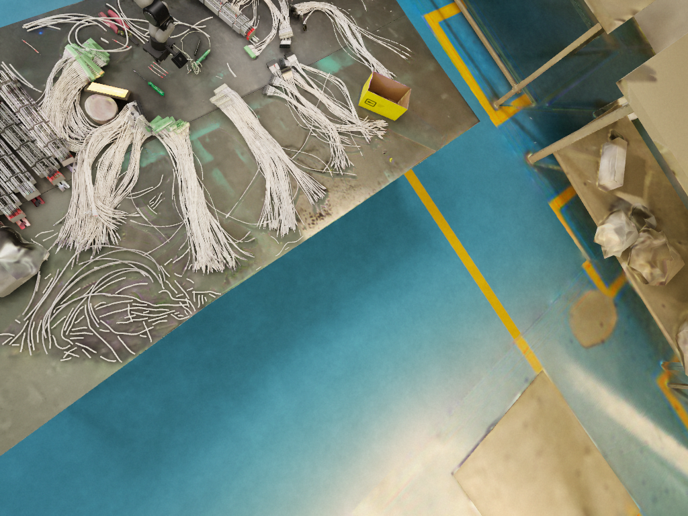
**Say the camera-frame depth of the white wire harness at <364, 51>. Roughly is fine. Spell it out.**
One hundred ninety-six centimetres.

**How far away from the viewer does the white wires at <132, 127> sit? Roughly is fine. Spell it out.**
One hundred fifty-two centimetres.

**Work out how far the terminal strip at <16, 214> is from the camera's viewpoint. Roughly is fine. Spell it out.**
One hundred thirty-two centimetres.

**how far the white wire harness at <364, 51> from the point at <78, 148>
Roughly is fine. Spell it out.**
One hundred thirty centimetres.

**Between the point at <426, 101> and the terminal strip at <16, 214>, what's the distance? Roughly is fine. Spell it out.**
One hundred seventy-six centimetres.

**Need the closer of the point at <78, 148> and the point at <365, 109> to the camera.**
The point at <78, 148>.

